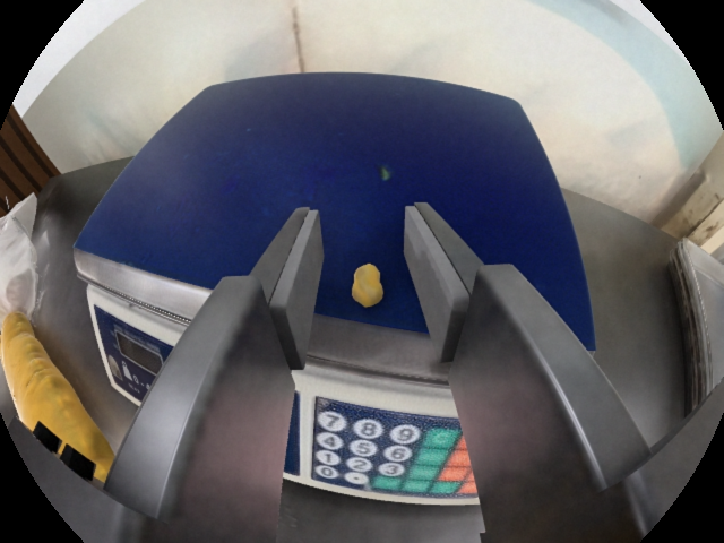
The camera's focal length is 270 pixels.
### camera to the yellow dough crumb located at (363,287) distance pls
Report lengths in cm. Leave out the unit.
9.0

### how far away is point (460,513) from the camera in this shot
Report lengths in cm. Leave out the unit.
13.1

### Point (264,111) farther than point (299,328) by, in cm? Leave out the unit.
11.2

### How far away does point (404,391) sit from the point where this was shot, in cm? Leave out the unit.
10.3

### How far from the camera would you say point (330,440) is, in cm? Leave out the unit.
11.4

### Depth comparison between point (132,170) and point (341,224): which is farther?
point (132,170)

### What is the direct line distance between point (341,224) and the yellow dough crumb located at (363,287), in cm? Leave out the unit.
3.3

